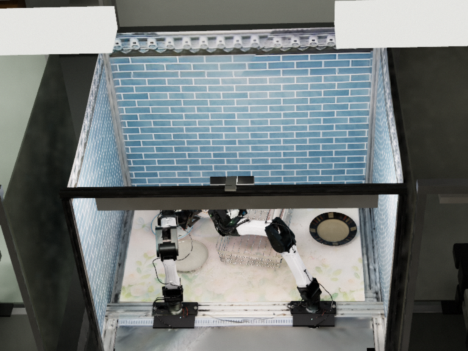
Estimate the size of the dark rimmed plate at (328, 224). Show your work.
Physical size ≈ 22.7 cm
Edge pixels: (309, 229), (356, 229)
Size in the image = 356 − 309 = 47 px
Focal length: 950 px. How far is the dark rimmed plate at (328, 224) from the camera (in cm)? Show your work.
Depth = focal length × physical size / size in the image = 950 × 22.7 / 47 = 458.8 cm
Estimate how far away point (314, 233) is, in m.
4.528
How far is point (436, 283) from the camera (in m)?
4.286
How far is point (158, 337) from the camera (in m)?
4.124
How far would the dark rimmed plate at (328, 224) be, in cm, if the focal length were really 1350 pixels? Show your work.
Depth = focal length × physical size / size in the image = 1350 × 22.7 / 47 = 652.0 cm
